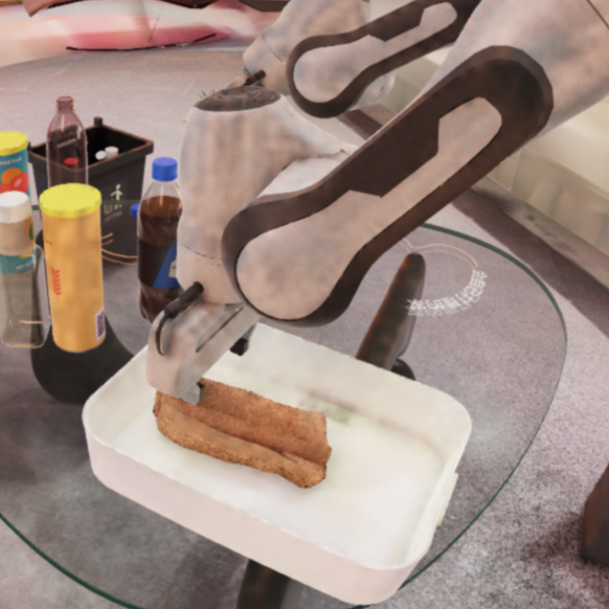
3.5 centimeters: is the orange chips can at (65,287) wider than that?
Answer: Yes.
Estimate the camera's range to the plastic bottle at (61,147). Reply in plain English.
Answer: Around 98.5 centimeters.
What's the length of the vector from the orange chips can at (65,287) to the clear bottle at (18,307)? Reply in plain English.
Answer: About 6.9 centimeters, straight-line.
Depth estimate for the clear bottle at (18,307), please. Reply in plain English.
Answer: About 79.8 centimeters from the camera.
